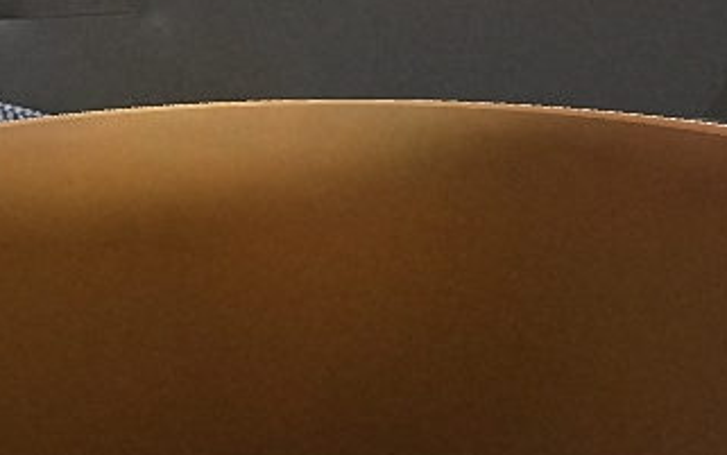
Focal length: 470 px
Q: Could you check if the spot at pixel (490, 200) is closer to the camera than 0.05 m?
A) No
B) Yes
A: A) No
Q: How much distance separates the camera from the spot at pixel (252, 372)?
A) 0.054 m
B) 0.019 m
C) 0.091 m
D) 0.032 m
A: C) 0.091 m
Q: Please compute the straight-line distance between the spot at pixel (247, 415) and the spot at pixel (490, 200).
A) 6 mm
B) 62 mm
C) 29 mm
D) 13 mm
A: B) 62 mm
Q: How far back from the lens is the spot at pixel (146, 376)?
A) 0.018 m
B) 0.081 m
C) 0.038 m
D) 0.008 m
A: B) 0.081 m
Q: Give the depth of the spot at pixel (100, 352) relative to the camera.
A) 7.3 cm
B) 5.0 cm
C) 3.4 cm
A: A) 7.3 cm
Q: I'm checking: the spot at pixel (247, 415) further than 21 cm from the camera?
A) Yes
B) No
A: B) No
